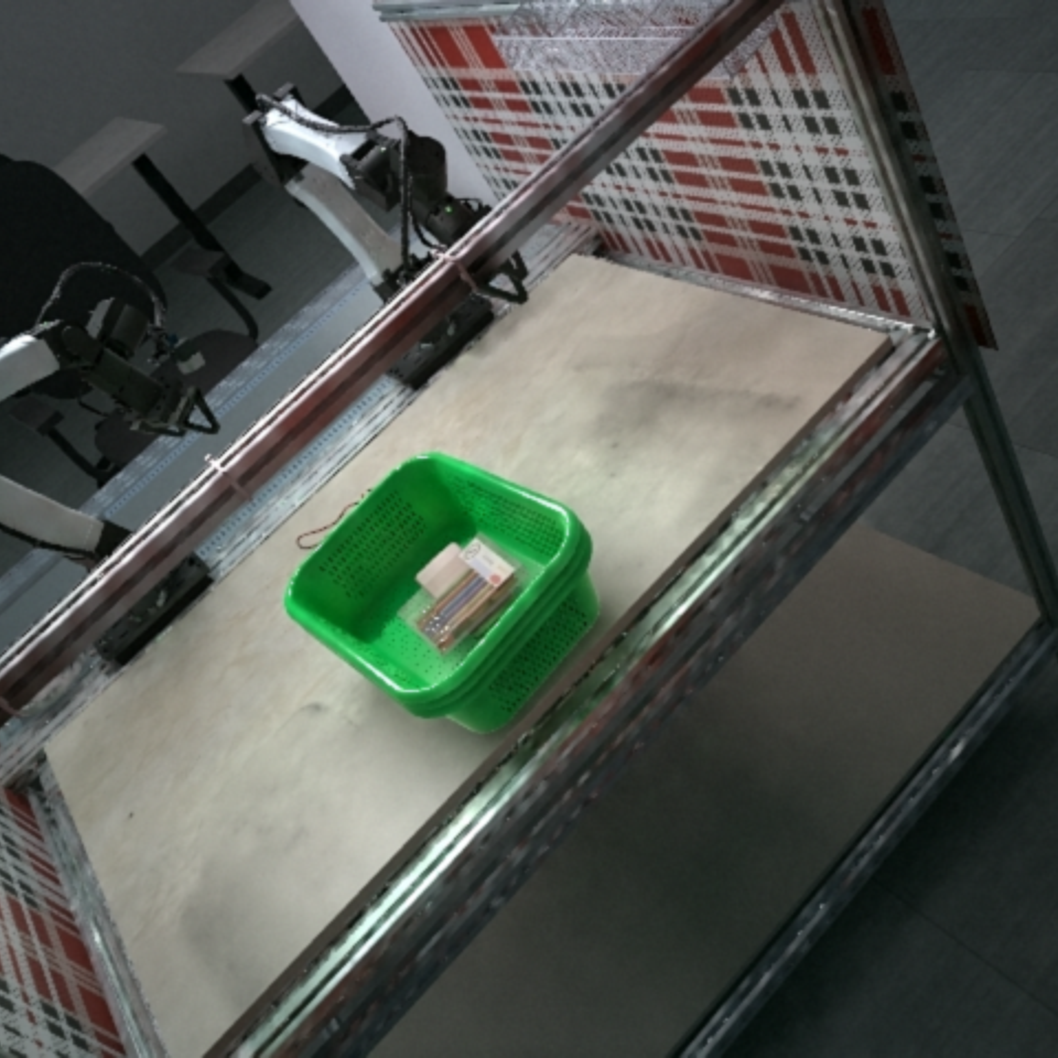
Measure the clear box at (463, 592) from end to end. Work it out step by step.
Physical size ≈ 13.8 cm
Opposite edges: (419, 636), (506, 551)
Apparent size = √((506 - 419)² + (636 - 551)²) = 122 px
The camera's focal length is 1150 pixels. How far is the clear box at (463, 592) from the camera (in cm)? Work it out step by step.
Distance from the camera = focal length · physical size / apparent size = 1150 · 13.8 / 122 = 130.1 cm
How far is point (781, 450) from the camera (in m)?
1.318
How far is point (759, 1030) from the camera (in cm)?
167.5
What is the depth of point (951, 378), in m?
1.394
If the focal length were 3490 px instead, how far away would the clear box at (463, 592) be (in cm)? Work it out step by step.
Distance from the camera = focal length · physical size / apparent size = 3490 · 13.8 / 122 = 394.8 cm
